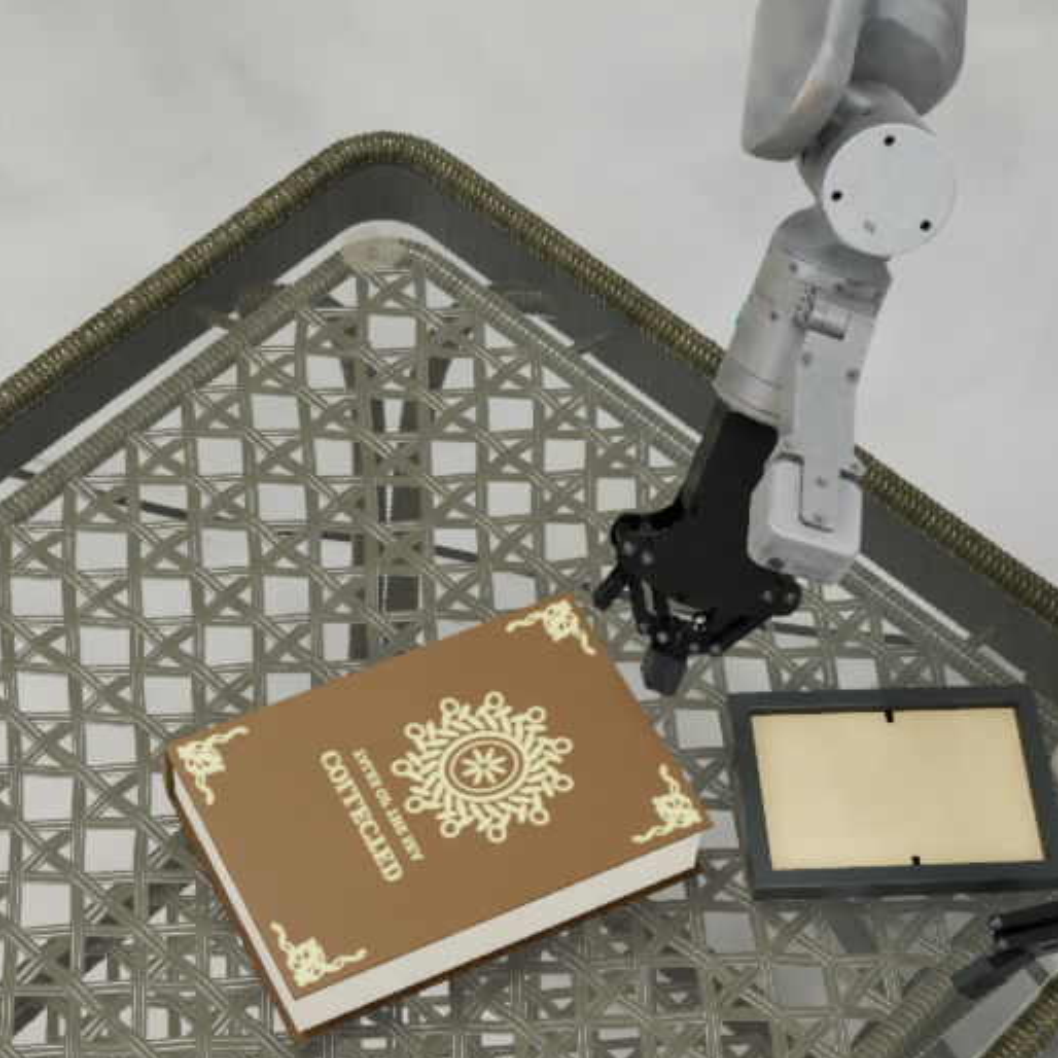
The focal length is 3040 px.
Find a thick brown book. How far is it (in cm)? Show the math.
Pixel: (412, 879)
Edges: (220, 898), (648, 718)
Span in pixels = sqrt((648 - 220)^2 + (898 - 718)^2) = 464 px
Actual span: about 22.1 cm
Depth = focal length * actual span / span in pixels = 3040 * 22.1 / 464 = 144.8 cm
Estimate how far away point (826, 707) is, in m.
1.51
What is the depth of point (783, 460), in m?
1.27
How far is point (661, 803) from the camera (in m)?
1.44
